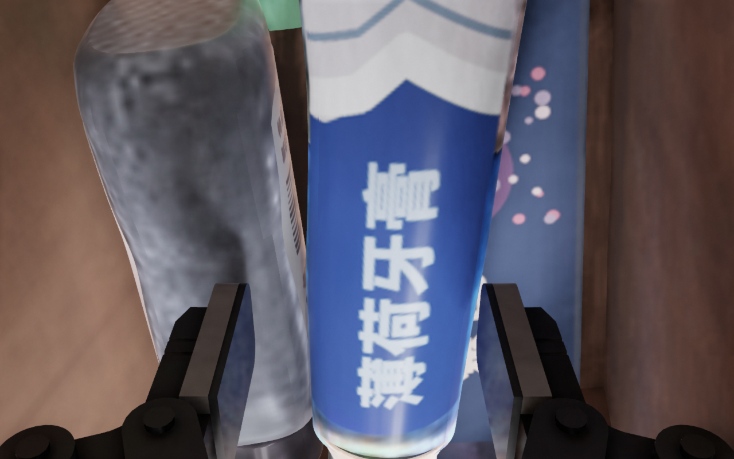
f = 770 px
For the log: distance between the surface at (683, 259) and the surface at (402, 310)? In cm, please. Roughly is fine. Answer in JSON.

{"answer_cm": 6}

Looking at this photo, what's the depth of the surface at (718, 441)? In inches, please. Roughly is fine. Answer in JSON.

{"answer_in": 5}

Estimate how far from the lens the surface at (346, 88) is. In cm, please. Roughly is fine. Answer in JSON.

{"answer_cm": 16}

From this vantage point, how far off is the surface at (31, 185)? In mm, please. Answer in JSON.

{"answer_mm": 168}

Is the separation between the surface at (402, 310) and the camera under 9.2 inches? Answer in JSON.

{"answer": true}

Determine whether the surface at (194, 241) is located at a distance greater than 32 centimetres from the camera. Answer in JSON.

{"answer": false}

